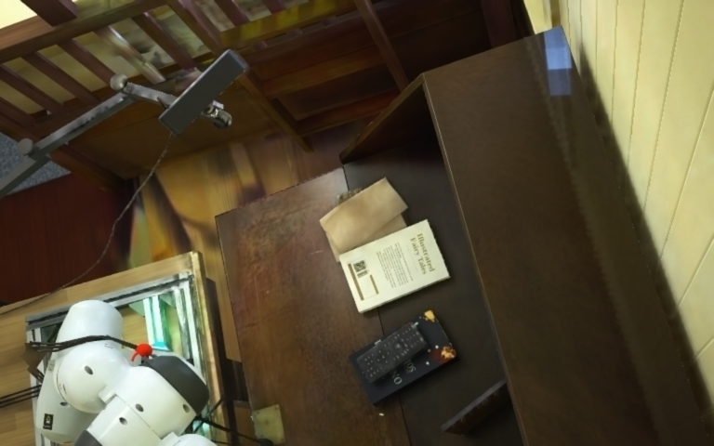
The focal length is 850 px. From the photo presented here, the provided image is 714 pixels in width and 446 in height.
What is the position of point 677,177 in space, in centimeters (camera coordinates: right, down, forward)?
(39.6, -5.7, 105.4)

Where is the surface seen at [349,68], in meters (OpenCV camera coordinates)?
(-0.022, -0.425, 2.340)

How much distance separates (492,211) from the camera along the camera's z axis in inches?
58.14

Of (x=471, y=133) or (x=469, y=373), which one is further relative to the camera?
(x=469, y=373)

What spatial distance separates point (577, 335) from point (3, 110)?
1.70 m

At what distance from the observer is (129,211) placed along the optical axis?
2.93m

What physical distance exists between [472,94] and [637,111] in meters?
0.40

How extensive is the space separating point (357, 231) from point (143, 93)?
0.52 meters

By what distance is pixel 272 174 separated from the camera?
2.82m

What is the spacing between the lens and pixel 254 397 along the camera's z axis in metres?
1.82

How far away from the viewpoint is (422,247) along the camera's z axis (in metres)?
1.74

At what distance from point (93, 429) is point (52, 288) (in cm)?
183.7

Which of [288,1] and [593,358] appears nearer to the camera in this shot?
[593,358]

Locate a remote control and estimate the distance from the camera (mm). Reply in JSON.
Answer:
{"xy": [376, 363], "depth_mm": 1664}

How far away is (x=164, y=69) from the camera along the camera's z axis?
8.598 feet

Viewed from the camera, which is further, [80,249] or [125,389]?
[80,249]

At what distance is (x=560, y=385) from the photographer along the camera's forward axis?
137.1 centimetres

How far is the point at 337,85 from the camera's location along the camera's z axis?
8.666ft
